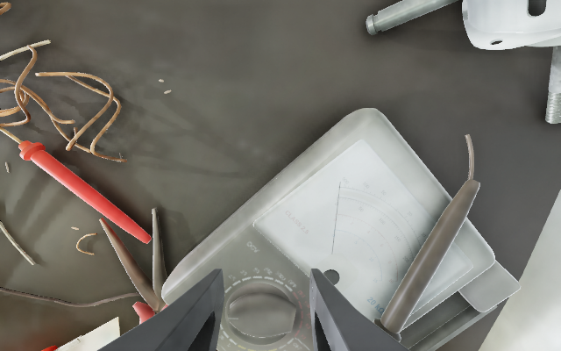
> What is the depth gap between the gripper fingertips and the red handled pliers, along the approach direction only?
59 millimeters.
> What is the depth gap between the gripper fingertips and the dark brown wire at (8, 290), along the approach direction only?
61 millimeters.
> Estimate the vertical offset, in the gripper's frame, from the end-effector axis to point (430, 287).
25 millimeters down.
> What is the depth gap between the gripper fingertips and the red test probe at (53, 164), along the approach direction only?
72 millimeters.
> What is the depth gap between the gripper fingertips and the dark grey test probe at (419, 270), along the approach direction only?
17 millimeters.
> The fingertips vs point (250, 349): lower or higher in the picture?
Higher.
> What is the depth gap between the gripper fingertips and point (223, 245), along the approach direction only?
32 millimeters.
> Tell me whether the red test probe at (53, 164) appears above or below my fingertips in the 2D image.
Above.
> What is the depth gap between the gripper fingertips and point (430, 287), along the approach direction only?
24 millimeters.
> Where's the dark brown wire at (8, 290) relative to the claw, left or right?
Left.
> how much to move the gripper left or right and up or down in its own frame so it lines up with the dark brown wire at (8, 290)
183 millimeters to the left, 63 millimeters down.
